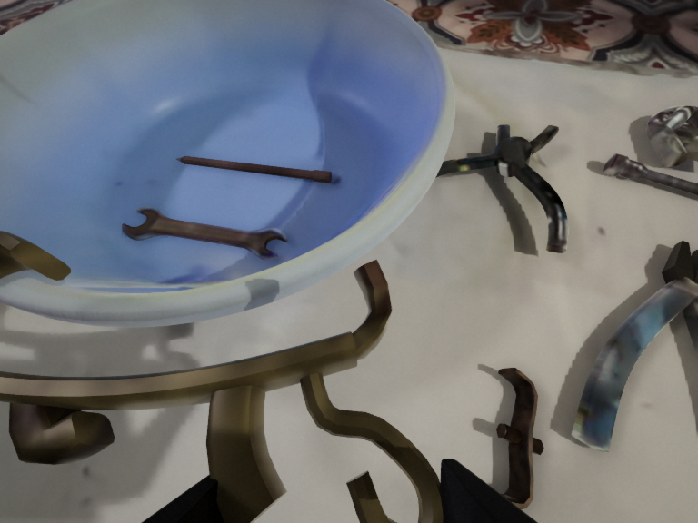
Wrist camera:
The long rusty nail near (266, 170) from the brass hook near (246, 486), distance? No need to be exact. 0.24 meters
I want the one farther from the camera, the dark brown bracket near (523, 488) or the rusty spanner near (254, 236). the rusty spanner
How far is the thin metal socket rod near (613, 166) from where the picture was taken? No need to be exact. 0.25 meters
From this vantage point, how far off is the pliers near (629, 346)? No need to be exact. 0.17 meters
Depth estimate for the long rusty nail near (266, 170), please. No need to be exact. 0.25 meters
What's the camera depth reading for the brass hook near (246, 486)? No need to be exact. 0.06 meters
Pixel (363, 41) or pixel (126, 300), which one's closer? pixel (126, 300)
